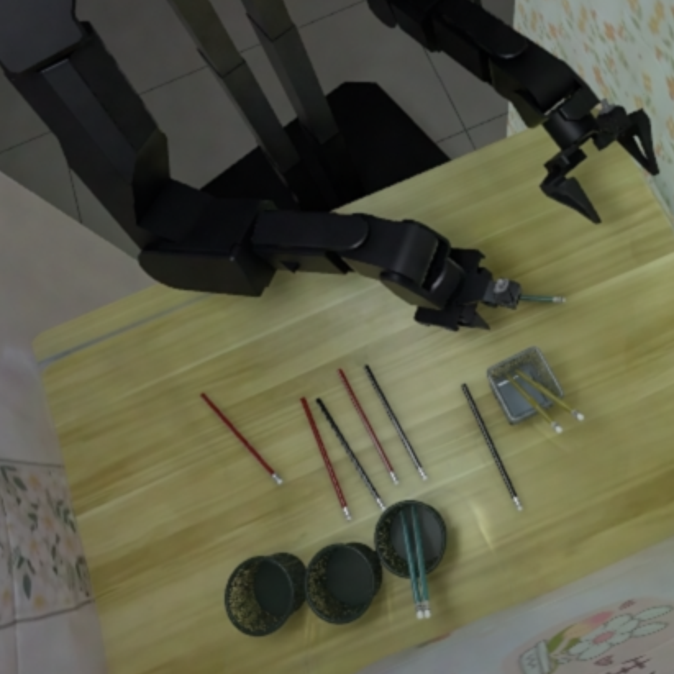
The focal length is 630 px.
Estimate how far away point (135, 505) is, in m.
0.92
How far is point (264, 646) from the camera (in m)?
0.83
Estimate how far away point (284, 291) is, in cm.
99.6
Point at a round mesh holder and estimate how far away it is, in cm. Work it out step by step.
Location: (276, 578)
Edge pixels: (232, 623), (298, 557)
Size in pixels = √((298 − 232)² + (623 − 557)²) = 93 px
Actual size ≈ 11.6 cm
Depth = focal length × actual size / size in pixels = 630 × 11.6 / 93 = 78.6 cm
